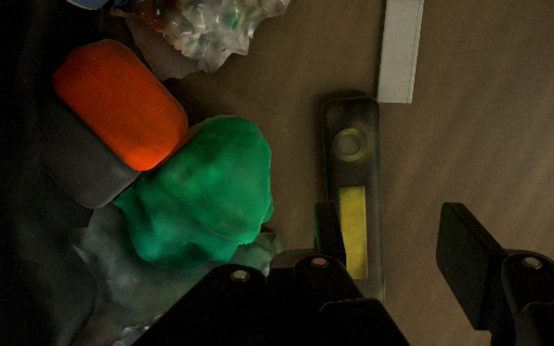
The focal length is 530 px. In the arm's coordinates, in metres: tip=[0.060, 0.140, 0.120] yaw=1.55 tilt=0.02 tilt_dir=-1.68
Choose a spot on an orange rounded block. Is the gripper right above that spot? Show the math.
Orange rounded block: at (115, 142)
Where the gripper would land: (359, 159)
Offset right in the image ≈ -0.093 m
Offset up in the image ≈ 0.020 m
Image right, in the arm's axes = (cos(yaw), sin(yaw)) = (cos(1.55), sin(1.55)) = (0.021, 1.000)
Image up, in the arm's axes = (-sin(yaw), cos(yaw)) = (-1.000, 0.021)
Move = offset right * image right + offset up * image up = -0.093 * (0.021, 1.000) + 0.020 * (-1.000, 0.021) = (-0.022, -0.093) m
Target = tip + move = (0.060, 0.140) + (-0.022, -0.093) = (0.038, 0.047) m
Length of the move = sqrt((-0.022)^2 + (-0.093)^2) = 0.096 m
Lined up (within 0.02 m)? 0.096 >= 0.02, so no
